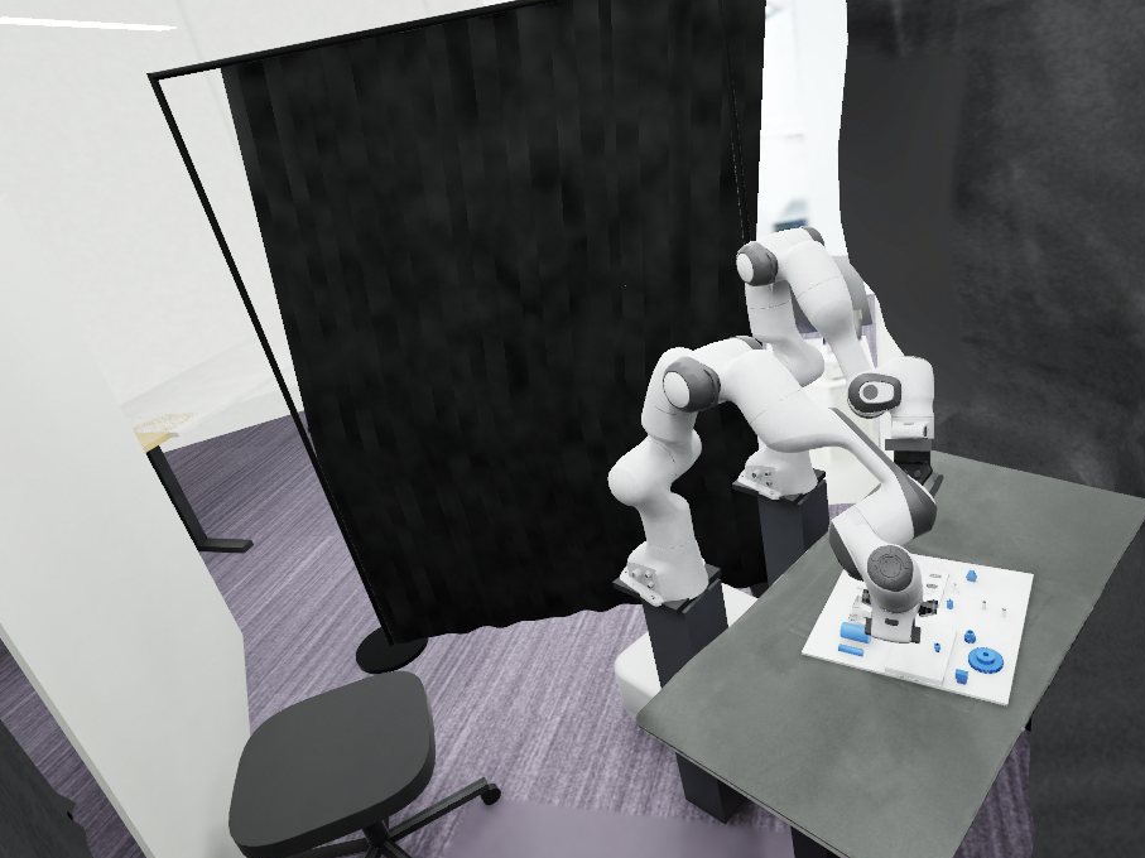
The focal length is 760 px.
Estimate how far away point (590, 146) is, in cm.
218.8
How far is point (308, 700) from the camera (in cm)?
209.0
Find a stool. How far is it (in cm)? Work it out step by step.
Pixel: (302, 762)
Edges: (232, 794), (501, 794)
Apparent size = 501 - 232 = 269 px
Real size ~ 73.0 cm
Distance from the camera = focal length * real size / apparent size = 760 * 73.0 / 269 = 206.2 cm
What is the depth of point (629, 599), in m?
2.929
